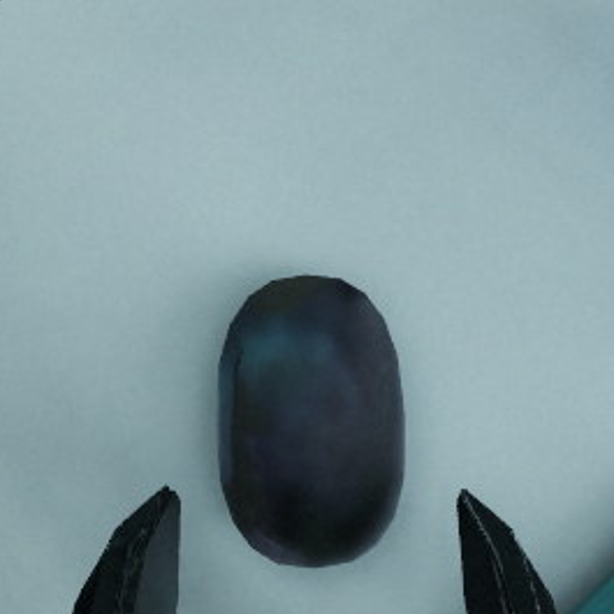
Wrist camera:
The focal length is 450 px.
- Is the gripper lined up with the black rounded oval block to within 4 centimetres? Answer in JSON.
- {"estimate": true}
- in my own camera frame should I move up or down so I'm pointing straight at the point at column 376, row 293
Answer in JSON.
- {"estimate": "up"}
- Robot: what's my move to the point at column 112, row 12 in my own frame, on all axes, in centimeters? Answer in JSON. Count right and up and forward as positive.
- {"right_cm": -13.2, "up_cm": 15.1, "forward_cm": 21.8}
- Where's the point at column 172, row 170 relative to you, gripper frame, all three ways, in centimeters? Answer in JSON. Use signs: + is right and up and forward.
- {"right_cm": -6.5, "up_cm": 6.1, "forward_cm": 12.1}
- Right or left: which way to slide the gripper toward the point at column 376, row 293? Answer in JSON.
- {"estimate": "right"}
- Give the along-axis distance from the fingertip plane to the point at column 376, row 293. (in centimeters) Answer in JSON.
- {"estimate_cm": 7.8}
